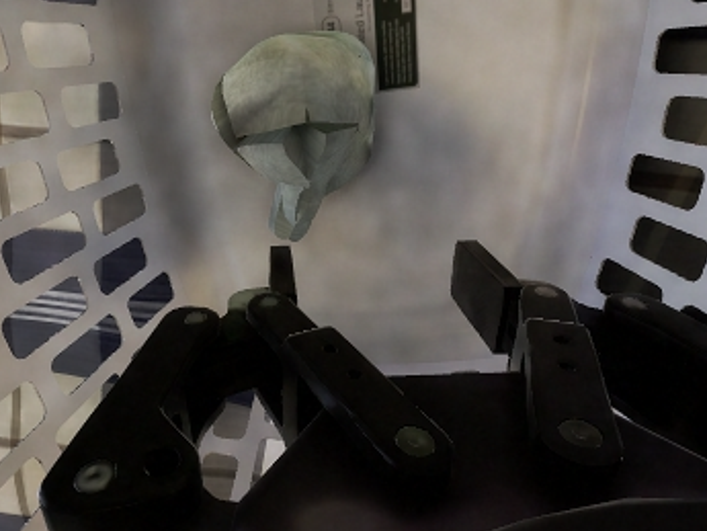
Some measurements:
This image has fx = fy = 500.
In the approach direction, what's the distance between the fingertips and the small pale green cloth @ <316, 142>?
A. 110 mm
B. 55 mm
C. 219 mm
A. 110 mm
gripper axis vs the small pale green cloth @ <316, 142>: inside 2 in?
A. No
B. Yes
B. Yes
